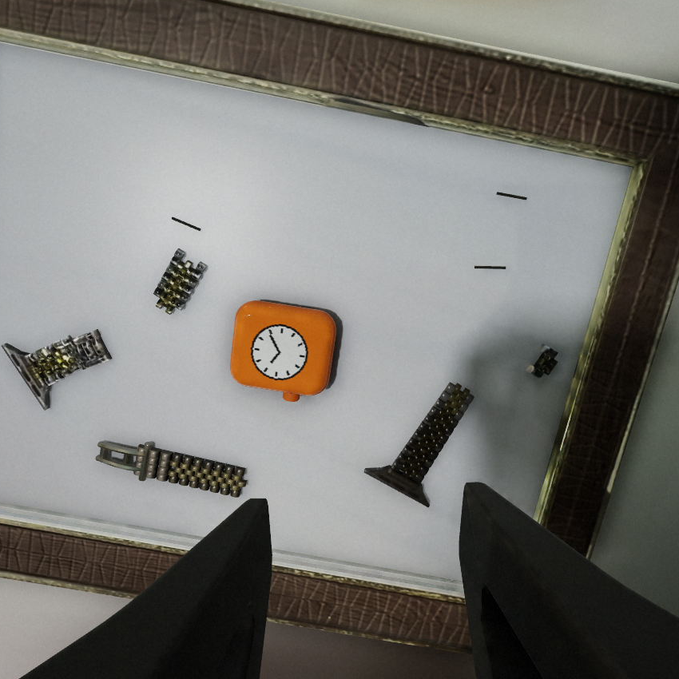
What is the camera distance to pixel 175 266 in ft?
0.692

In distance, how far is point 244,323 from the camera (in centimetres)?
20.5

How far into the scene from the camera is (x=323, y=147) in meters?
0.201

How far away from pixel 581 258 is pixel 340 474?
136 millimetres

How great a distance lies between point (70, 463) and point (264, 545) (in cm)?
19.0

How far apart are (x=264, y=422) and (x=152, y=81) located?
0.463ft

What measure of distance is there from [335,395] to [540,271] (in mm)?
98

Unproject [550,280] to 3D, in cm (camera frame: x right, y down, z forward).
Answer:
(8.6, -2.4, 20.8)

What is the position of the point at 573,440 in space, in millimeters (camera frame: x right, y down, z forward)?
(99, 43, 218)

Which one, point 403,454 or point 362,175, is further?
point 403,454

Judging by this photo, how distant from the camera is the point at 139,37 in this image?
0.190 metres

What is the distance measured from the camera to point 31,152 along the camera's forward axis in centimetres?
20.6

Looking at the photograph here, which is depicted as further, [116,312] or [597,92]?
[116,312]

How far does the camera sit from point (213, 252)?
0.693 ft

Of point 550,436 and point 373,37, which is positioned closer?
point 373,37

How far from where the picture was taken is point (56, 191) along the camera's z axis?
8.21 inches

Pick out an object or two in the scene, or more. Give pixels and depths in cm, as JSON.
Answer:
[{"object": "watch band", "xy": [61, 356], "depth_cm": 22.1}, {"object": "orange watch", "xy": [261, 344], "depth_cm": 20.6}]

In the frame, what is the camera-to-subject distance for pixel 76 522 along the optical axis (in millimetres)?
238
